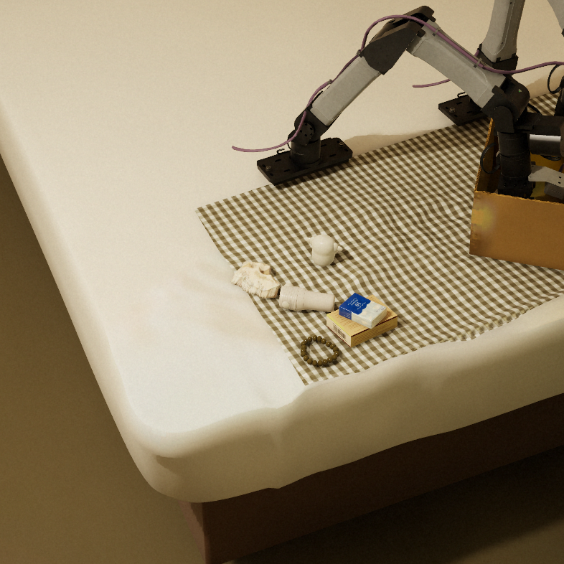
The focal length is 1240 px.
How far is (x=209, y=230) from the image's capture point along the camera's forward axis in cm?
249.6

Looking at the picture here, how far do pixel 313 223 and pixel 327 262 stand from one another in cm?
13.0

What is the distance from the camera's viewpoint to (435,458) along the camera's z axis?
2.703m

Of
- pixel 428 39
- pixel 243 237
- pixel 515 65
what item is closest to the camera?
pixel 428 39

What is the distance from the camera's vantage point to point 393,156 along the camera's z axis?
2685mm

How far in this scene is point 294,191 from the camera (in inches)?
102.12

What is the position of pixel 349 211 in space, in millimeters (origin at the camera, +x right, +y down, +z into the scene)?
(138, -144, 2536)

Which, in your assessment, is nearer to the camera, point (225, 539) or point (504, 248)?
point (504, 248)

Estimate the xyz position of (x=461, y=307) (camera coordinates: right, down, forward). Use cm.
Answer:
(33.5, 4.8, 233.1)

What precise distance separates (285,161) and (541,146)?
1.851 ft

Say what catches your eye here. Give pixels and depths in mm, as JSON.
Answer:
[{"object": "off-white ribbed cylinder", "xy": [298, 301], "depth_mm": 2297}, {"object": "white toy", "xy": [325, 254], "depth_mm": 2397}, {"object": "blue-white pocket tissue pack", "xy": [369, 318], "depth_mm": 2224}, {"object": "tan medicine carton", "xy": [351, 336], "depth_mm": 2221}]

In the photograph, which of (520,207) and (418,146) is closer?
(520,207)

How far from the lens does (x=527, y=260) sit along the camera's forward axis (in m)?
2.416

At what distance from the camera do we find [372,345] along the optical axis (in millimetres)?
2243

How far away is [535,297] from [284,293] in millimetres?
473

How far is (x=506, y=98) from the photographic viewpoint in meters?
2.263

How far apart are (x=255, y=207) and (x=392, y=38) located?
477mm

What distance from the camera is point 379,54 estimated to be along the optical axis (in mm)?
2314
